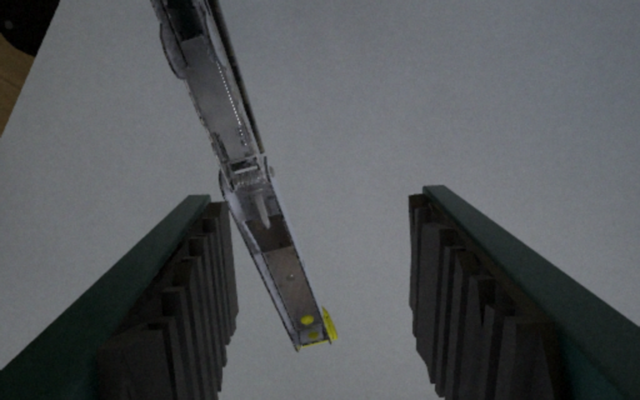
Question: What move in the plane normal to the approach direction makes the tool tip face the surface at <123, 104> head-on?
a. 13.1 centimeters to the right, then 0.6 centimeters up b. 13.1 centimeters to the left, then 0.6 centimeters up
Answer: b.

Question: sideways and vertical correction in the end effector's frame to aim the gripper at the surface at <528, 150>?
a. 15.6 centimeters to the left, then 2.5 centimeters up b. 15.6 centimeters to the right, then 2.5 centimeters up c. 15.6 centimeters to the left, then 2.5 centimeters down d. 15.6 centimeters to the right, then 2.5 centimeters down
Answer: d.

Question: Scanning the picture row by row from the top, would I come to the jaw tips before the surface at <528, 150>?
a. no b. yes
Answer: a.

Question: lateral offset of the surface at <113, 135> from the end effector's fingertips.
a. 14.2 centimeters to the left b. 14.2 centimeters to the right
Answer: a.

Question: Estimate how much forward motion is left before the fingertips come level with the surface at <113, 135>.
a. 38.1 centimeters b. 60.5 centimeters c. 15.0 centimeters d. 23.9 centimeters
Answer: d.

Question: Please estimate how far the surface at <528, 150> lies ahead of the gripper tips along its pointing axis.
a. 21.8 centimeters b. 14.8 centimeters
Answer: a.

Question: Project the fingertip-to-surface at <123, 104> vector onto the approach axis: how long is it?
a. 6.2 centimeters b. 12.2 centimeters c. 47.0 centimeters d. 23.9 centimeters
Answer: d.

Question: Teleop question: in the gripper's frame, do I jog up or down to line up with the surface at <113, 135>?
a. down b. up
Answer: a.

